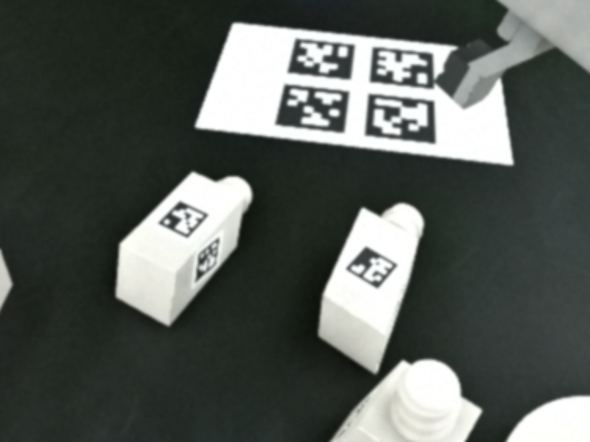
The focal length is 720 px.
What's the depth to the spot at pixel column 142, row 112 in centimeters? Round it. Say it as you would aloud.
Forty-eight centimetres
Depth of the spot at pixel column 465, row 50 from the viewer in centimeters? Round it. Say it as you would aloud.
Twenty-five centimetres
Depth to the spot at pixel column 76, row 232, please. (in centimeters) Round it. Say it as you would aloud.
Forty-one centimetres
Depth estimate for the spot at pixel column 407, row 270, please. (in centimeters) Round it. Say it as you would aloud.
Thirty-six centimetres
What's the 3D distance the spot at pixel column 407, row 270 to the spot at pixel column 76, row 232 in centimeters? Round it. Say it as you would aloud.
Nineteen centimetres
